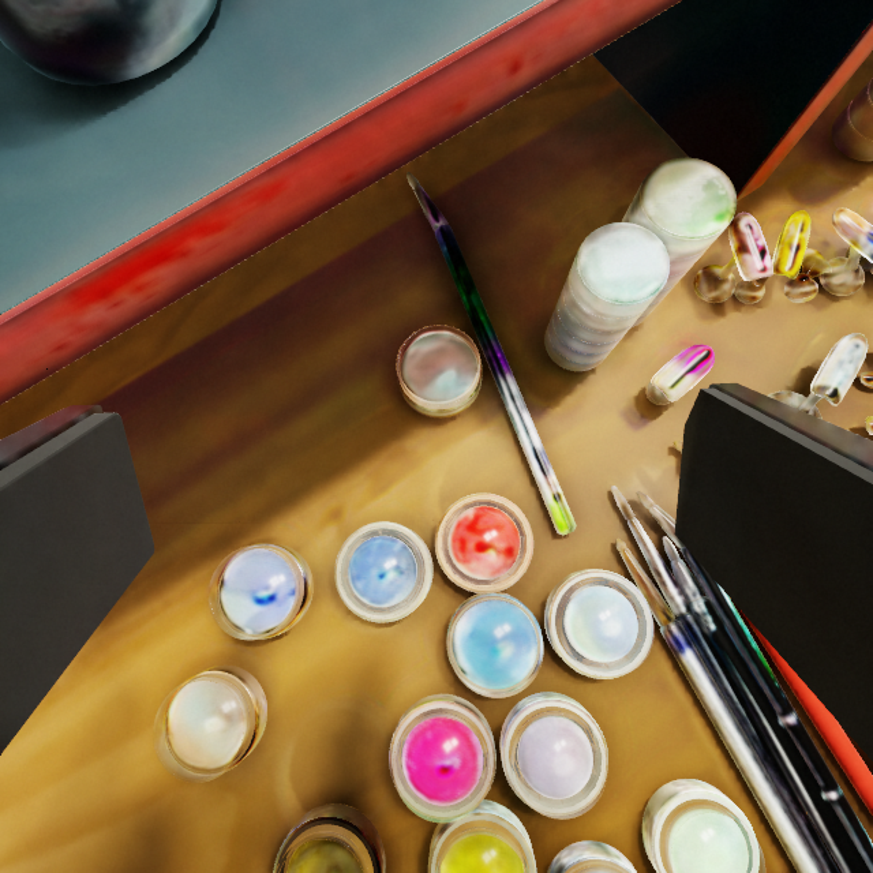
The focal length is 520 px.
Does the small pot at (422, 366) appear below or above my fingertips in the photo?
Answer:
In the photo, the small pot at (422, 366) is above the fingertips.
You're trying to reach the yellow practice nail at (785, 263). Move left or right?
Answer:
It's right for the yellow practice nail at (785, 263).
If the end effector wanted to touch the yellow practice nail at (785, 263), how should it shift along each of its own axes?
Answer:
In the end effector's own frame, reaching the yellow practice nail at (785, 263) takes a move of 6.1 inches to the right, 0.7 inches up and 5.8 inches forward.
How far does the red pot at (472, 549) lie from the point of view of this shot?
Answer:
The depth is 7.9 inches.
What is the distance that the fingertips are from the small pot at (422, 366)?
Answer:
Something like 5.7 inches.
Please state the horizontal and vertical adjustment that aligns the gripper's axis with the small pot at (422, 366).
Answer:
Aligning the claw with the small pot at (422, 366) in the gripper's own frame takes 0.2 inches to the right and 0.8 inches down.
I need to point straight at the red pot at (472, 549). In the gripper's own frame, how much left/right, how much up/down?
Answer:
You'd move 0.9 inches to the right and 3.2 inches down.
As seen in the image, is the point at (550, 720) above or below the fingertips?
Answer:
In the image, the point at (550, 720) is below the fingertips.
